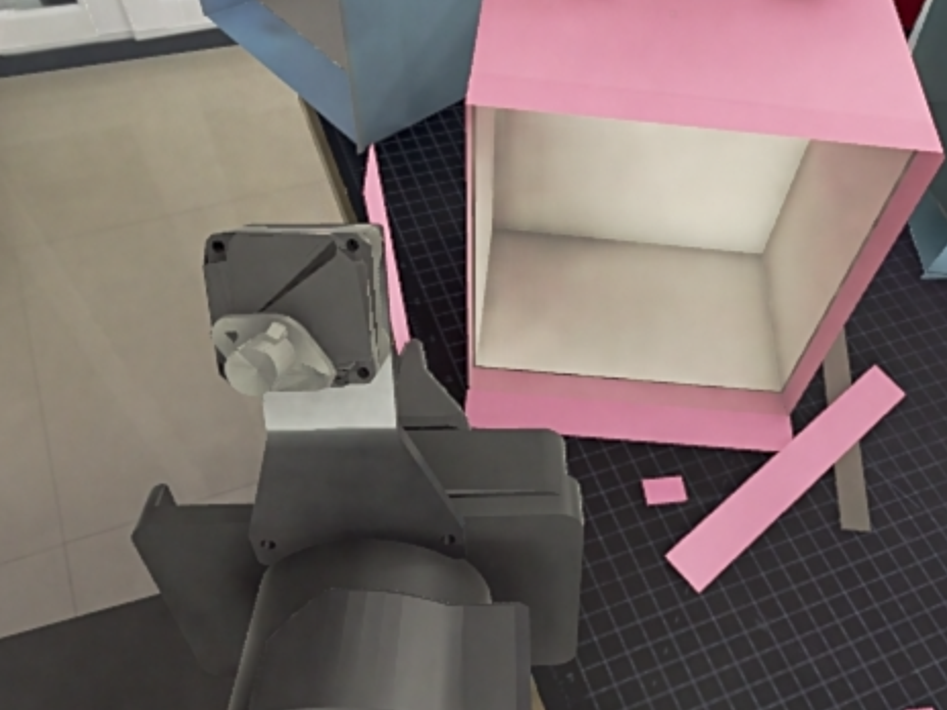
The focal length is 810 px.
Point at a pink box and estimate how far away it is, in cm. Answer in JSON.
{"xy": [656, 145], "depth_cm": 38.7}
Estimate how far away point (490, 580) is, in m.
0.20
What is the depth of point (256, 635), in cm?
17.4
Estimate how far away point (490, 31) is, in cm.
26.9
